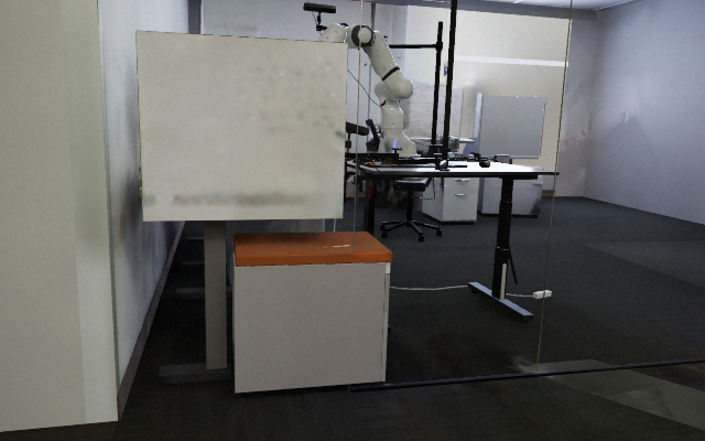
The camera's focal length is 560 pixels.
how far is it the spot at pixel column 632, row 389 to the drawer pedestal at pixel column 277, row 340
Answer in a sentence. The spot at pixel column 632, row 389 and the drawer pedestal at pixel column 277, row 340 are 1.45 meters apart.
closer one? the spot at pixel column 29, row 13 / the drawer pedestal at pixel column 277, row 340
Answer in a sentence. In the depth comparison of the spot at pixel column 29, row 13 and the drawer pedestal at pixel column 277, row 340, the closer one is the spot at pixel column 29, row 13.
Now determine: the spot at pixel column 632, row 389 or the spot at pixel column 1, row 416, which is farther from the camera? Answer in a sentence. Between the spot at pixel column 632, row 389 and the spot at pixel column 1, row 416, the object deeper in the scene is the spot at pixel column 632, row 389.
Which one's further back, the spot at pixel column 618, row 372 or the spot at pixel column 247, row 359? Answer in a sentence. Looking at the spot at pixel column 618, row 372 and the spot at pixel column 247, row 359, the one further back is the spot at pixel column 618, row 372.
